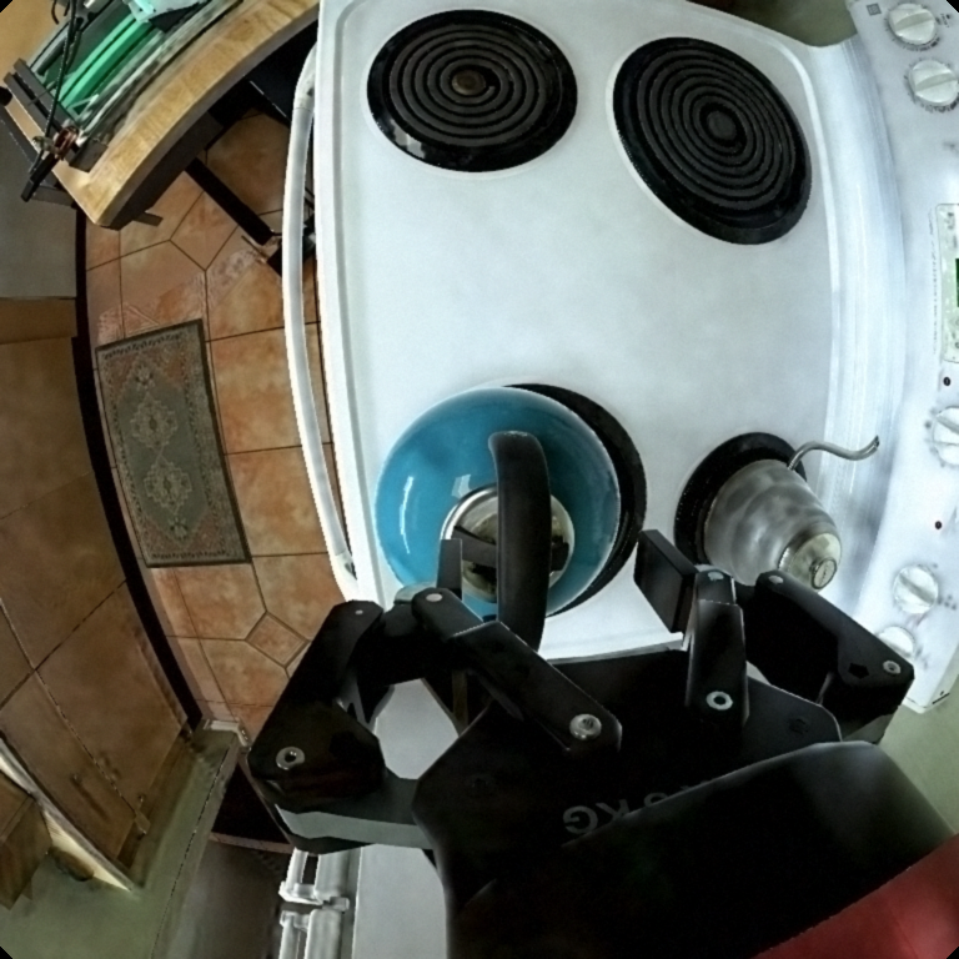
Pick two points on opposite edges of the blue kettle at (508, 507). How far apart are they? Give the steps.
Actual size ~ 18.3 cm
Edges: (389, 449), (608, 556)
Size in pixels = sqrt((608 - 389)**2 + (556 - 449)**2) = 244 px
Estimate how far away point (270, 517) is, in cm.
134.5
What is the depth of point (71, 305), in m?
0.992
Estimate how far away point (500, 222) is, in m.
0.355
